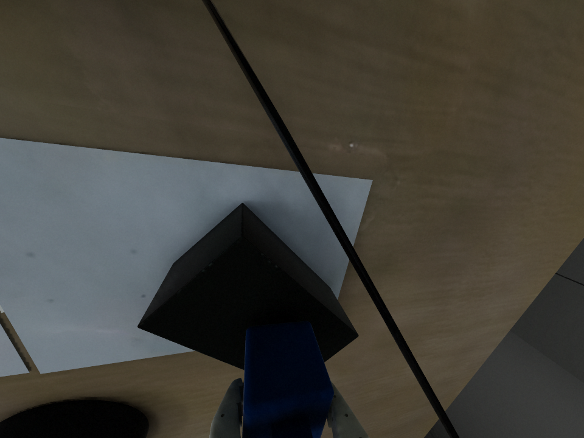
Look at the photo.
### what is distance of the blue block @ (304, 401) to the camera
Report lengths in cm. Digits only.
8.1

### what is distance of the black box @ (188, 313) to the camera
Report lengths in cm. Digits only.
11.1

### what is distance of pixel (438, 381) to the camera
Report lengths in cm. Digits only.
43.5

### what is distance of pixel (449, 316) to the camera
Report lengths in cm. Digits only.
32.4

